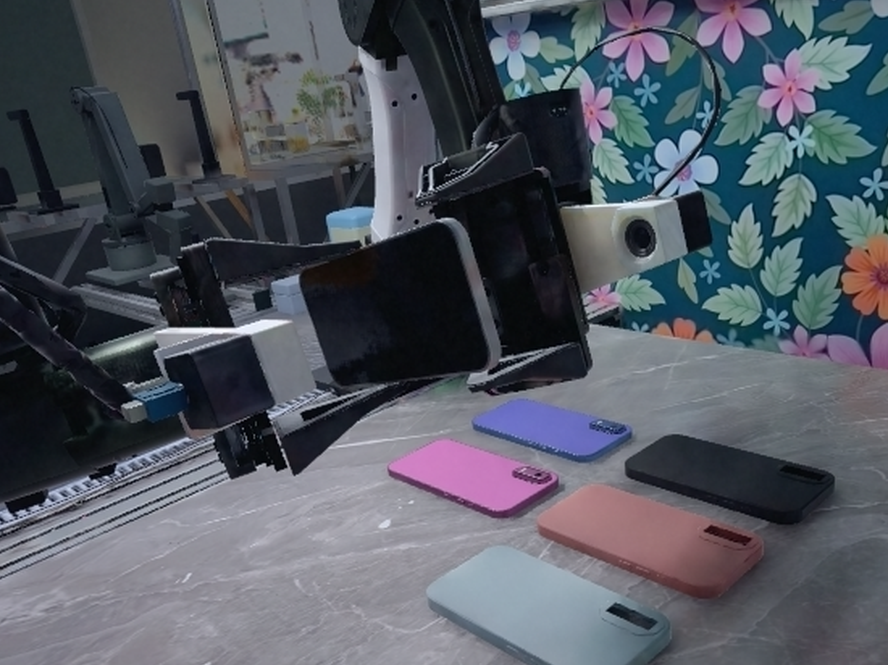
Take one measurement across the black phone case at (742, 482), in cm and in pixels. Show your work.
Physical span ≈ 15.2 cm
Opposite edges: (633, 455), (821, 502)
Span in the image = √((821 - 633)² + (502 - 455)²) = 194 px
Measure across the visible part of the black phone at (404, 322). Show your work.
Physical span ≈ 7.2 cm
Opposite edges: (377, 240), (423, 378)
Span in the image = √((423 - 377)² + (378 - 240)²) = 145 px
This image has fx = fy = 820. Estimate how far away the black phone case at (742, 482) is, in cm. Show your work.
Depth = focal length × physical span / span in the image = 820 × 15.2 / 194 = 64.2 cm
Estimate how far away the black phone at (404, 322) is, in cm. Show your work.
Depth = focal length × physical span / span in the image = 820 × 7.2 / 145 = 40.7 cm
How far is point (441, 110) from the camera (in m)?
0.624
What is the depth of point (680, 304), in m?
1.046
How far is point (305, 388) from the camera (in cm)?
33.1
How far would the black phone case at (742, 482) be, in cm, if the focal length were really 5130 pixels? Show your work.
Depth = focal length × physical span / span in the image = 5130 × 15.2 / 194 = 401.9 cm
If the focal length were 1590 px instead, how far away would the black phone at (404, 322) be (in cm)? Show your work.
Depth = focal length × physical span / span in the image = 1590 × 7.2 / 145 = 79.0 cm
